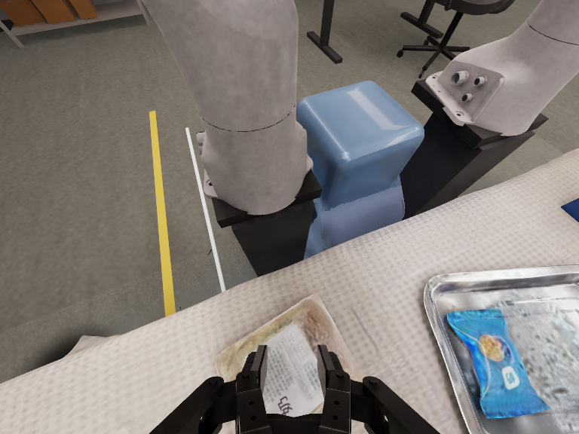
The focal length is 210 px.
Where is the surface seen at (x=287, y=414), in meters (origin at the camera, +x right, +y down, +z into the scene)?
(-0.002, 0.181, 0.195)

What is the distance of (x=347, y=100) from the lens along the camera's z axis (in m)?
0.440

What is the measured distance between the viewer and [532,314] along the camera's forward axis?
27.2 centimetres

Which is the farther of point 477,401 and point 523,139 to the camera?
point 523,139

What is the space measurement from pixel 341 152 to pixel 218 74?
10.18 inches

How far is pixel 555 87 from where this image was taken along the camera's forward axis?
1.129ft

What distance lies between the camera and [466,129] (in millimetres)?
419

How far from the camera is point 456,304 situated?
278 mm

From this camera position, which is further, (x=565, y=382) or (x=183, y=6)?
(x=565, y=382)

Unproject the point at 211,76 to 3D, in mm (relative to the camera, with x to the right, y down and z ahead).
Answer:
(-61, -110, 166)

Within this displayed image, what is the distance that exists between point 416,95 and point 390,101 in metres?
0.117

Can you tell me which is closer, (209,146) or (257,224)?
(209,146)

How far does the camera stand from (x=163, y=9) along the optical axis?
0.135 m

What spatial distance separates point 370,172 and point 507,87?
0.251m

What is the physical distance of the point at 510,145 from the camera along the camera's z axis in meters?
0.449

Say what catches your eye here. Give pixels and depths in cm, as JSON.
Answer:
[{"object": "blue small snack bag", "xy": [510, 381], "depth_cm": 22.5}]

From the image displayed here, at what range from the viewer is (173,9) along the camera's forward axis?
132mm

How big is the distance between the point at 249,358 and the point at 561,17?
1.866 feet
